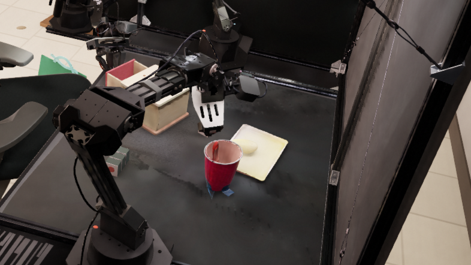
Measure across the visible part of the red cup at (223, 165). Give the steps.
Physical size: about 13.9 cm
Edges: (222, 139), (225, 194)
Apparent size = sqrt((225 - 222)^2 + (194 - 139)^2) = 55 px
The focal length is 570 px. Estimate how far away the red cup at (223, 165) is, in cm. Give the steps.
Depth = focal length * physical size / apparent size = 570 * 13.9 / 55 = 144.1 cm
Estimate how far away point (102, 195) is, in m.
1.033
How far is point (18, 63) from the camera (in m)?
1.975
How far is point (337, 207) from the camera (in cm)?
143.8
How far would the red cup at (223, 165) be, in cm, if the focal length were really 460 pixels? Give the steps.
Depth = focal length * physical size / apparent size = 460 * 13.9 / 55 = 116.3 cm
